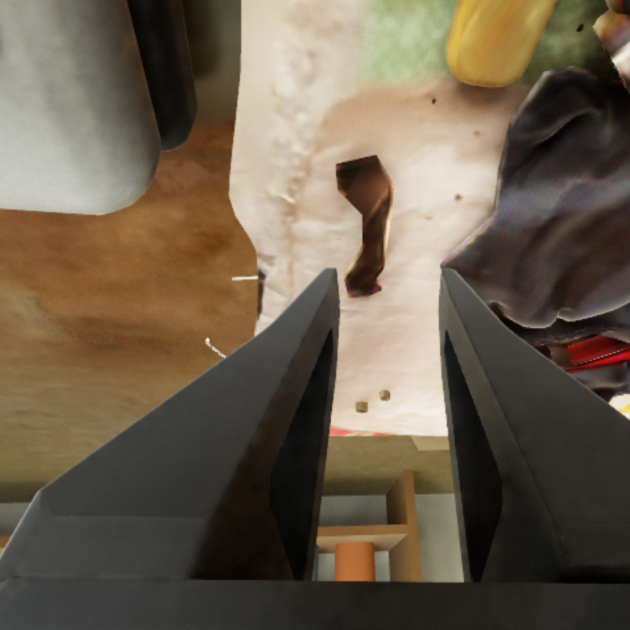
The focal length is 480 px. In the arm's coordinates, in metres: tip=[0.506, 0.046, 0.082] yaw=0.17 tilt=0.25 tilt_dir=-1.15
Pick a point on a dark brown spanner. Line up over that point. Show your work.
Dark brown spanner: pixel (361, 175)
Spot straight below the gripper: (381, 184)
Offset right in the image: about -0.006 m
Offset up in the image: about 0.003 m
Image right, in the arm's axes = (cos(yaw), sin(yaw)) = (cos(0.17), sin(0.17)) = (0.986, 0.169)
Image up, in the arm's axes = (-sin(yaw), cos(yaw)) = (-0.169, 0.986)
Move = offset right * image right + offset up * image up = -0.006 * (0.986, 0.169) + 0.003 * (-0.169, 0.986) = (-0.006, 0.002) m
New position = tip + move = (0.506, 0.046) + (-0.006, 0.002) = (0.500, 0.048) m
Distance to move = sqrt((-0.006)^2 + 0.002^2) = 0.006 m
Lined up before moving (within 0.02 m)? 0.006 < 0.02, so yes
